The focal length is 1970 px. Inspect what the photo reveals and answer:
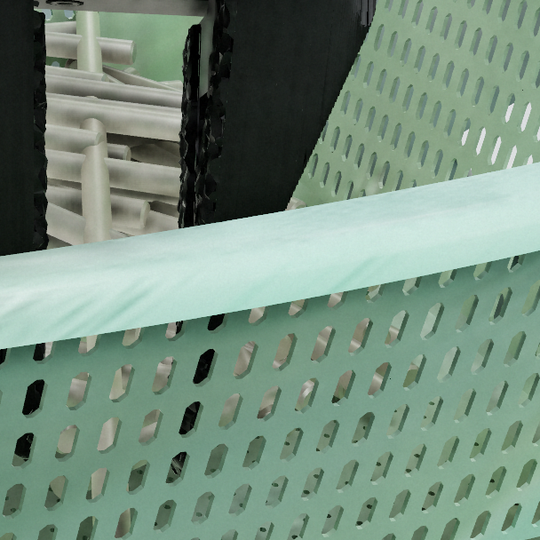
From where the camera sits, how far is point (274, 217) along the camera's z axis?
25.1cm

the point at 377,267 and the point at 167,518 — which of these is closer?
the point at 377,267

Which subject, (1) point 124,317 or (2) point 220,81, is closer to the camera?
(1) point 124,317

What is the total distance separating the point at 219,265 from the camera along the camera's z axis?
9.42 inches

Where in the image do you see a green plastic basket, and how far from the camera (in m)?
(247, 539), 0.297 m

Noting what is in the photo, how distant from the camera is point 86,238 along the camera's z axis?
1.287ft

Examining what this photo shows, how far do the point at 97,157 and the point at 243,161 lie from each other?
0.141m

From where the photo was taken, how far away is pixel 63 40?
1.595ft

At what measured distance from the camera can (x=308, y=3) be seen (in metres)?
0.280

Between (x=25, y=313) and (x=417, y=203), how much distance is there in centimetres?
5.6

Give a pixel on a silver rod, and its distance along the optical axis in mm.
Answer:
(98, 172), 417 mm

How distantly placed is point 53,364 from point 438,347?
62 mm

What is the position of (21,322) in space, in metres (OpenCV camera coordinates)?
(-0.029, 0.006, 0.230)

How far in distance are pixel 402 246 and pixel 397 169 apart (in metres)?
0.189

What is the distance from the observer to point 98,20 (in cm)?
50.0

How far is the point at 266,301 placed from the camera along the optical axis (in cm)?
24.2

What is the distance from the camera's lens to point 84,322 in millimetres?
233

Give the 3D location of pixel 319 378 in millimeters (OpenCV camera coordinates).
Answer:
(7, 16, 280)

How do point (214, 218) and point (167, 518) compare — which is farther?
point (167, 518)
